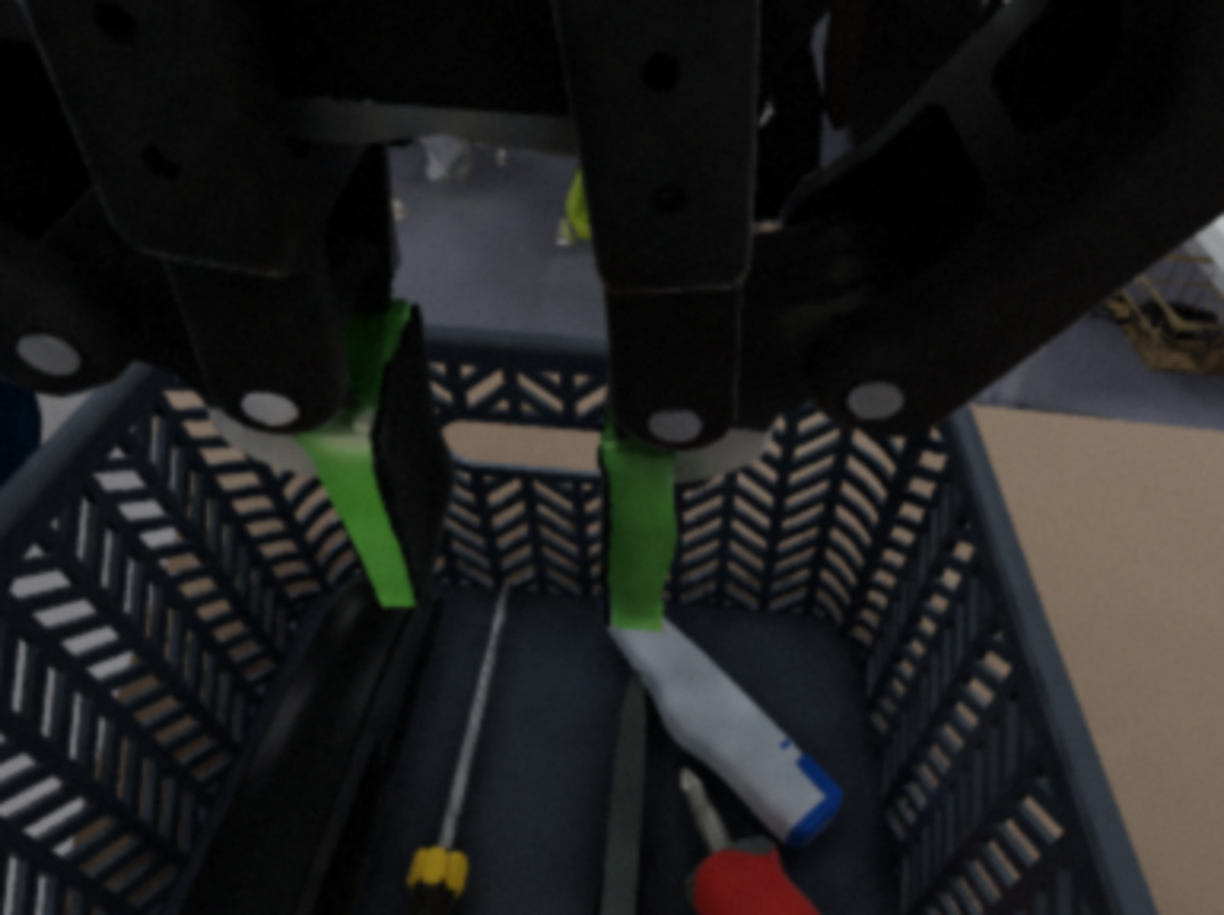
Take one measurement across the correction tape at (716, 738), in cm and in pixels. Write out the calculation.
Real size ≈ 2.5 cm
Edges: (689, 752), (744, 696)
Size in the image = √((744 − 689)² + (752 − 696)²) = 78 px
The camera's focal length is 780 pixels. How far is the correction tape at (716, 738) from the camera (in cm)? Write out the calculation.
Distance from the camera = focal length × real size ÷ size in the image = 780 × 2.5 ÷ 78 = 25.0 cm
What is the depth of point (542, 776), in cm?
25.2
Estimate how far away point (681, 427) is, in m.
0.08
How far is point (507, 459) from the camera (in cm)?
36.4
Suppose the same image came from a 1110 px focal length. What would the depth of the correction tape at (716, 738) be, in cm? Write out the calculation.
Distance from the camera = focal length × real size ÷ size in the image = 1110 × 2.5 ÷ 78 = 35.6 cm
